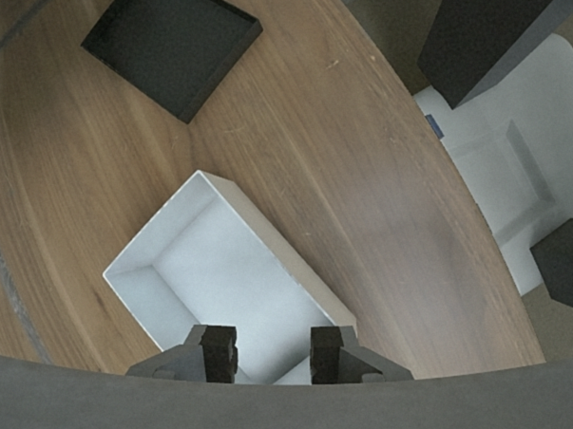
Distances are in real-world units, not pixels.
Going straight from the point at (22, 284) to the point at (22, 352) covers 8.9 centimeters.
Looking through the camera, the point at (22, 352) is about 36.5 centimeters away.
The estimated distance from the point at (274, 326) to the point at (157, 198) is 15.7 centimeters.
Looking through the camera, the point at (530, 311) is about 106.7 centimeters away.
